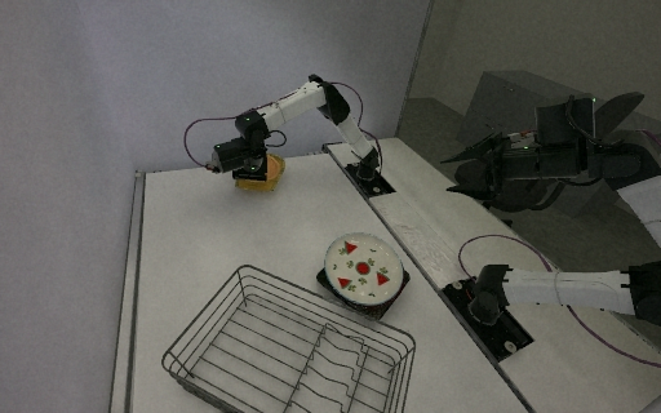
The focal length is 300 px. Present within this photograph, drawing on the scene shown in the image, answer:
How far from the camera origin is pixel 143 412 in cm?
53.8

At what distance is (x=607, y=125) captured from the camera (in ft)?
4.652

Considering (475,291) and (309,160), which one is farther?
(309,160)

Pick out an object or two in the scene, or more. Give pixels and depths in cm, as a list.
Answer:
- white plate (372, 271): 77.0 cm
- wire dish rack (212, 400): 52.0 cm

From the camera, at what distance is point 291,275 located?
0.801m

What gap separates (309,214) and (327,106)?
347 millimetres

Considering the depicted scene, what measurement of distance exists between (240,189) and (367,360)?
2.263 feet

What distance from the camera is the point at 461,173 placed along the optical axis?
1.878m

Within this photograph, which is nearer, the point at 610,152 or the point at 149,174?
the point at 610,152

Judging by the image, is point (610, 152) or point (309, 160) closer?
point (610, 152)

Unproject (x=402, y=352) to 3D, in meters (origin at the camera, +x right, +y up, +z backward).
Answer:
(0.160, -0.328, -0.674)

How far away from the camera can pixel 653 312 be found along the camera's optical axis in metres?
0.479

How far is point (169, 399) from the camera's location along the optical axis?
0.557 metres

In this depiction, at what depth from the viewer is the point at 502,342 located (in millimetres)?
693

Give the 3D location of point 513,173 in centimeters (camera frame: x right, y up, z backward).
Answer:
(32.3, 5.8, -53.4)

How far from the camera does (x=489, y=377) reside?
655 mm

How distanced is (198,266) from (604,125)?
180.0cm

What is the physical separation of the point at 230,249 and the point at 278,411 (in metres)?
0.425
